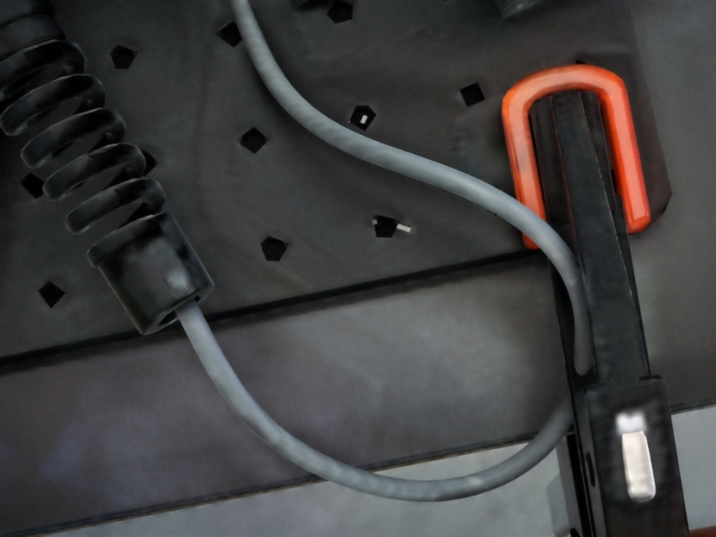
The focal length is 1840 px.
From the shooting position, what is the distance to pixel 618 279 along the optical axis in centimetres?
37.4

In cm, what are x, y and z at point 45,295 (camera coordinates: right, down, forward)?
(-7.0, 0.6, 41.3)

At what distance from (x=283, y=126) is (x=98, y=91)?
0.168 ft

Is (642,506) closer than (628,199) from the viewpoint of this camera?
Yes

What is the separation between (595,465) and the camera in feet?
1.210

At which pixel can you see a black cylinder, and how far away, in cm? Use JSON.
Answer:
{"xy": [142, 275], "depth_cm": 36.7}

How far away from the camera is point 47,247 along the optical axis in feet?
1.350

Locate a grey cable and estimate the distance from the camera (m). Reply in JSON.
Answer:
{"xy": [469, 182], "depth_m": 0.381}

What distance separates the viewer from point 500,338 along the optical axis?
41.7 centimetres

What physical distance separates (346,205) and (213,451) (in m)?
0.063

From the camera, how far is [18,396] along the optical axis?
1.375 feet

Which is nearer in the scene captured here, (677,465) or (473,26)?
(677,465)

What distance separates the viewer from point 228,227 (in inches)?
16.16

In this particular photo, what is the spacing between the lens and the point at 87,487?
1.363 feet

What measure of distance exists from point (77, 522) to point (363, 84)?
0.387ft

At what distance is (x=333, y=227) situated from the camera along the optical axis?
409 millimetres

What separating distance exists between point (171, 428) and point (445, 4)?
4.50 inches

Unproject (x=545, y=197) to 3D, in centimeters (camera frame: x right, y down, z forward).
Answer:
(4.1, -1.5, 39.9)
